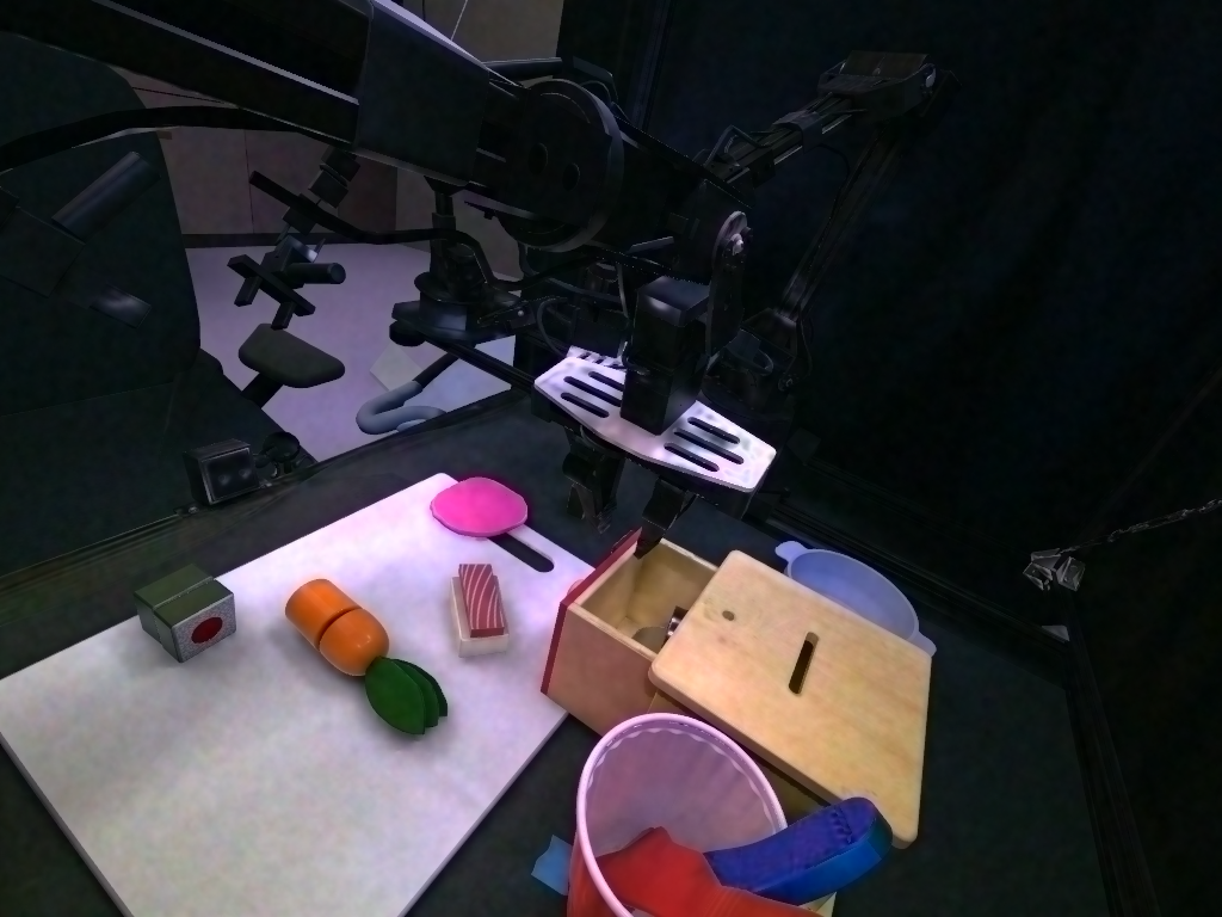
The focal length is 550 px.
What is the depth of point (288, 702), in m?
0.358
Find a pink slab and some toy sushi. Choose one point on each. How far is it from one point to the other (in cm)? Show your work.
Pink slab: pixel (492, 499), depth ≈ 57.7 cm
Toy sushi: pixel (176, 628), depth ≈ 34.7 cm
Difference in the image plane ≈ 16.2 cm
Depth difference = 57.7 − 34.7 = 23.0 cm
Straight-line distance = √(difference in the image plane² + depth difference²) = √(16.2² + 23.0²) = 28.1 cm
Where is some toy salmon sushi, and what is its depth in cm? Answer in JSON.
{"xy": [474, 597], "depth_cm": 42.6}
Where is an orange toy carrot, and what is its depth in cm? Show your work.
Location: (403, 709)
Edge pixels: (334, 621), (434, 725)
Size in the image = √((434 − 334)² + (725 − 621)²) = 144 px
Physical size ≈ 9.7 cm
Distance from the camera = focal length × physical size ÷ size in the image = 550 × 9.7 ÷ 144 = 37.0 cm
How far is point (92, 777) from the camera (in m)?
0.300
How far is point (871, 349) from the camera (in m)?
0.770
